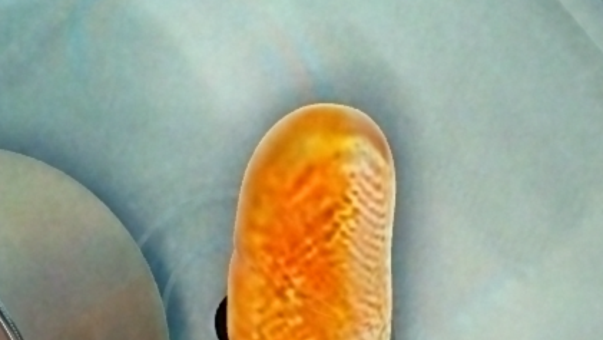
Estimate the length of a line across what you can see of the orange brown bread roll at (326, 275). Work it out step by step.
Physical span ≈ 3.2 cm
Endpoints: (229, 268), (390, 280)
Apparent span = sqrt((390 - 229)^2 + (280 - 268)^2) = 161 px
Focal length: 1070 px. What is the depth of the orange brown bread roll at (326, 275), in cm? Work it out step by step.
Distance = focal length * physical span / apparent span = 1070 * 3.2 / 161 = 21.3 cm
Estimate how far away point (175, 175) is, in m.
0.236
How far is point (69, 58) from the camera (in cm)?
24.0
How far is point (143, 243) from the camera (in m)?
0.241
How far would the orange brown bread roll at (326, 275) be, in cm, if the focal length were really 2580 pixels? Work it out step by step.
Distance = focal length * physical span / apparent span = 2580 * 3.2 / 161 = 51.3 cm
